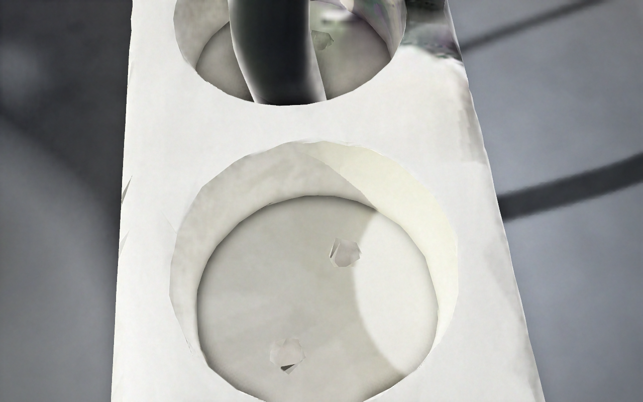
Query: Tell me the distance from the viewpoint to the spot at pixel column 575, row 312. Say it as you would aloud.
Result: Twelve centimetres.
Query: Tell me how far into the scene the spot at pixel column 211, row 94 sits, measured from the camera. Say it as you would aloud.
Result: Ten centimetres.
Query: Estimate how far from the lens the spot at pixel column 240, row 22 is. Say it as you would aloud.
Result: Ten centimetres.
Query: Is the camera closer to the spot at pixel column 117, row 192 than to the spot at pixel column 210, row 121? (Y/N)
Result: N.
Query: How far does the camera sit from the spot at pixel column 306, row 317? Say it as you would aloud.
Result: Ten centimetres.
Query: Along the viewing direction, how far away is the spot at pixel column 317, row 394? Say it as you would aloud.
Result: Ten centimetres.
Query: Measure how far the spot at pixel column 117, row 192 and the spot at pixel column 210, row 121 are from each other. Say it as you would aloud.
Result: Five centimetres.
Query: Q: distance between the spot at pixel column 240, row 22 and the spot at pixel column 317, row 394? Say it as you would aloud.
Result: Six centimetres.
